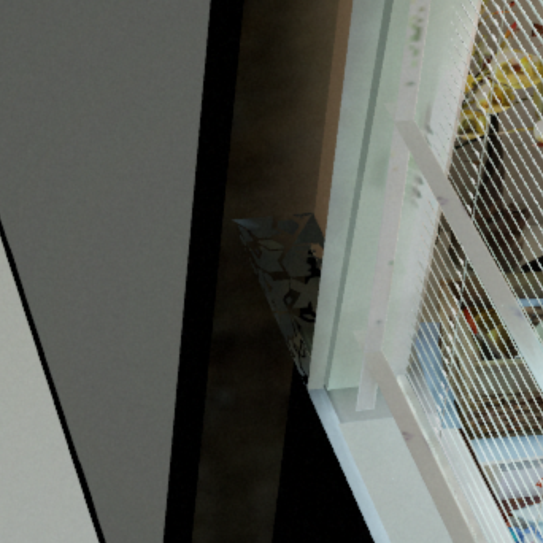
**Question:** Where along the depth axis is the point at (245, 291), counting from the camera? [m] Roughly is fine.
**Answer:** about 3.8m

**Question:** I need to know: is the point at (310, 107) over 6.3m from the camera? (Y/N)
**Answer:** N

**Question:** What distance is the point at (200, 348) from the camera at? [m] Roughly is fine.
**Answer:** about 3.9m

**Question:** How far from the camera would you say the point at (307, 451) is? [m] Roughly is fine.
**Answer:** about 3.8m

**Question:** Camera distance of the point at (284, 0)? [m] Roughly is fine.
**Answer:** about 3.5m

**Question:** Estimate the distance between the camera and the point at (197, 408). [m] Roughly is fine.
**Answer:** about 3.9m

